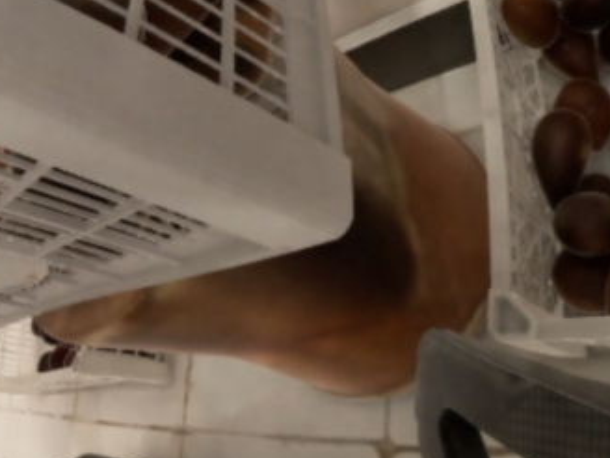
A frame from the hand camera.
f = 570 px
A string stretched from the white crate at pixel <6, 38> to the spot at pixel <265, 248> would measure 128 millimeters.
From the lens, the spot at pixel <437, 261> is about 420 millimeters away.
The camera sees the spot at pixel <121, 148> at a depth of 139 millimeters.
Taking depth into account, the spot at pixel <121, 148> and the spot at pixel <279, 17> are 180 millimeters apart.
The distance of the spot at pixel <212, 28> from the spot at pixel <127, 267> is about 122 millimeters.
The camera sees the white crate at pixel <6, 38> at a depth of 110 millimeters.
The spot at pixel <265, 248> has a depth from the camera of 216 millimeters.
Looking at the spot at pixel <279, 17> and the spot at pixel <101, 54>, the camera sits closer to the spot at pixel <101, 54>.
